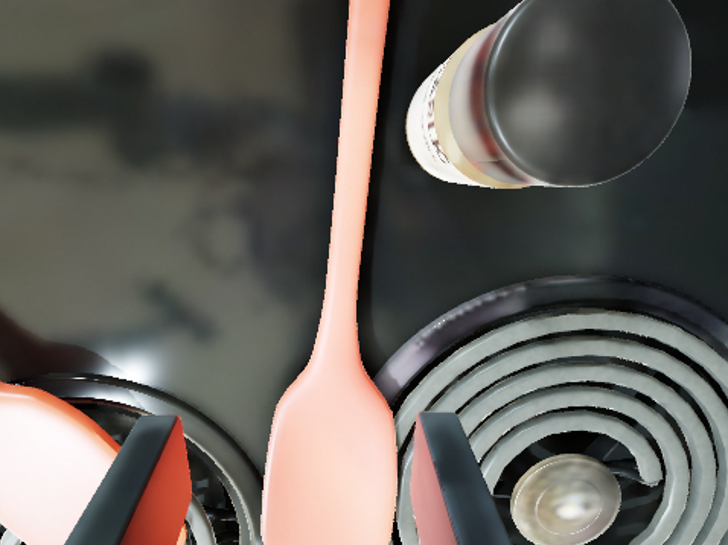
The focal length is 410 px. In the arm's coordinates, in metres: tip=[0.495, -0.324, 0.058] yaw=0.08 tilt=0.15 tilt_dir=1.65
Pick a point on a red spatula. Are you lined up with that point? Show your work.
Red spatula: pixel (341, 460)
Spot straight below the gripper: (314, 292)
Gap right in the image ≈ 0.012 m
Gap up in the image ≈ -0.071 m
Image right, in the arm's axes = (cos(yaw), sin(yaw)) = (cos(0.08), sin(0.08)) = (0.997, 0.080)
Image up, in the arm's axes = (-sin(yaw), cos(yaw)) = (-0.080, 0.997)
Move = gap right × image right + gap up × image up = 0.012 × (0.997, 0.080) + (-0.071) × (-0.080, 0.997) = (0.018, -0.070) m
Goal = tip + move = (0.495, -0.324) + (0.018, -0.070) = (0.513, -0.394) m
Length of the move = √(0.018² + (-0.070)²) = 0.072 m
Lined up (within 0.02 m)? 0.072 ≥ 0.02, so no
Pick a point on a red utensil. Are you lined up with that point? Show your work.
Red utensil: pixel (40, 472)
Spot straight below the gripper: (314, 292)
Gap right in the image ≈ -0.114 m
Gap up in the image ≈ -0.071 m
Image right, in the arm's axes = (cos(yaw), sin(yaw)) = (cos(0.08), sin(0.08)) = (0.997, 0.080)
Image up, in the arm's axes = (-sin(yaw), cos(yaw)) = (-0.080, 0.997)
Move = gap right × image right + gap up × image up = -0.114 × (0.997, 0.080) + (-0.071) × (-0.080, 0.997) = (-0.108, -0.080) m
Goal = tip + move = (0.495, -0.324) + (-0.108, -0.080) = (0.387, -0.404) m
Length of the move = √((-0.108)² + (-0.080)²) = 0.134 m
Lined up (within 0.02 m)? 0.134 ≥ 0.02, so no
